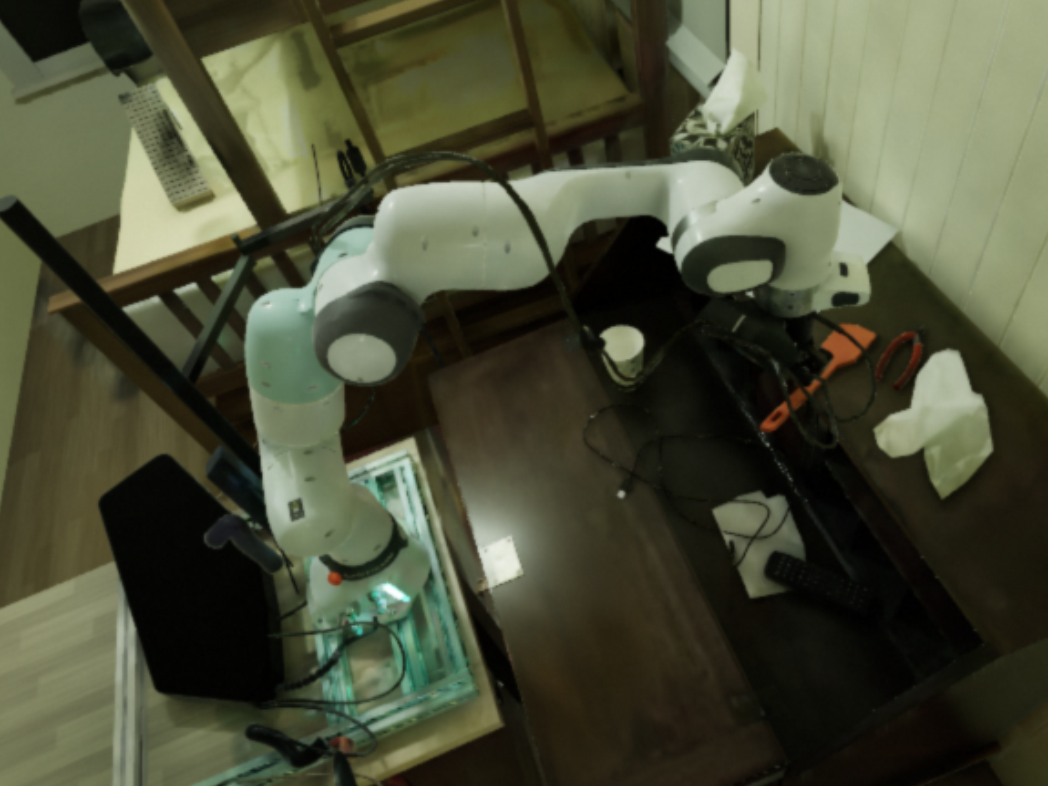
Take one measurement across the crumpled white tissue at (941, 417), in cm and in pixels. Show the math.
Physical size ~ 13.6 cm
Edge pixels: (913, 394), (989, 455)
Apparent size = sqrt((989 - 913)**2 + (455 - 394)**2) = 97 px
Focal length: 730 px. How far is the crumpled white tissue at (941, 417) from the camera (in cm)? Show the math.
Distance = focal length * physical size / apparent size = 730 * 13.6 / 97 = 102.4 cm
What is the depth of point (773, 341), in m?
0.844
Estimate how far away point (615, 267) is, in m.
1.538
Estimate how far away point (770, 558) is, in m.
1.178
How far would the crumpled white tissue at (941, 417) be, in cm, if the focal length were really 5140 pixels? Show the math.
Distance = focal length * physical size / apparent size = 5140 * 13.6 / 97 = 720.7 cm
